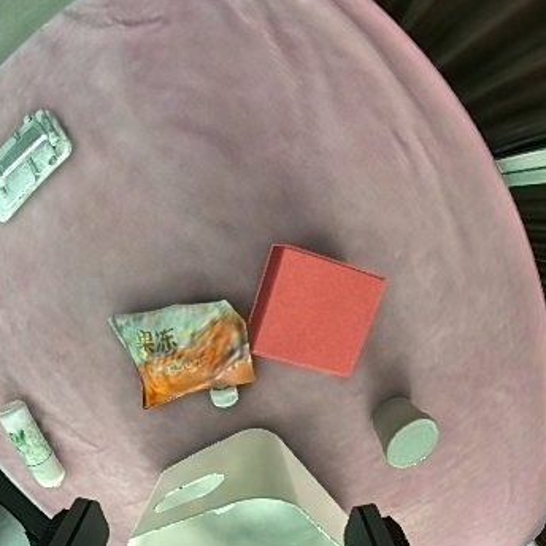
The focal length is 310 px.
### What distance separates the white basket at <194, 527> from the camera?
248 millimeters

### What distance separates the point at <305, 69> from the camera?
238 millimeters

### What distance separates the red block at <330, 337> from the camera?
187 millimeters

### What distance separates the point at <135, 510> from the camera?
264 millimeters

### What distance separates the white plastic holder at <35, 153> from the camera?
208 millimeters

